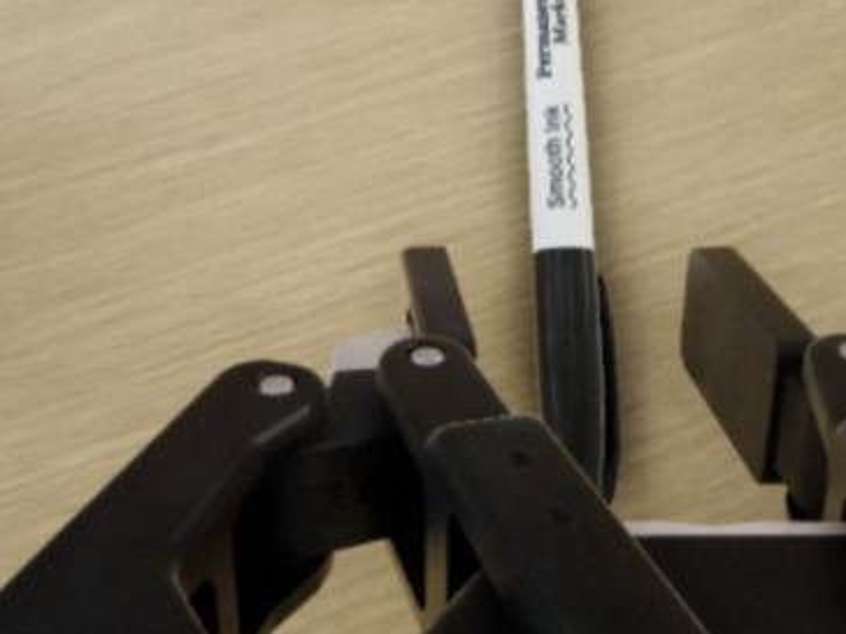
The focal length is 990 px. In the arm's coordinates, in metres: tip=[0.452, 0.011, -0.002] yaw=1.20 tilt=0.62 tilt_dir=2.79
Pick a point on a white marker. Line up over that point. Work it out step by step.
White marker: at (565, 154)
Going straight down, the gripper lands at: (539, 321)
Gap right in the image ≈ 0.007 m
Gap up in the image ≈ 0.034 m
Image right, in the arm's axes = (cos(yaw), sin(yaw)) = (cos(1.20), sin(1.20)) = (0.362, 0.932)
Image up, in the arm's axes = (-sin(yaw), cos(yaw)) = (-0.932, 0.362)
Move = gap right · image right + gap up · image up = 0.007 · (0.362, 0.932) + 0.034 · (-0.932, 0.362) = (-0.029, 0.019) m
Target = tip + move = (0.452, 0.011) + (-0.029, 0.019) = (0.423, 0.030) m
Length of the move = √((-0.029)² + 0.019²) = 0.035 m
Lined up to begin with (within 0.02 m)? 0.035 ≥ 0.02, so no
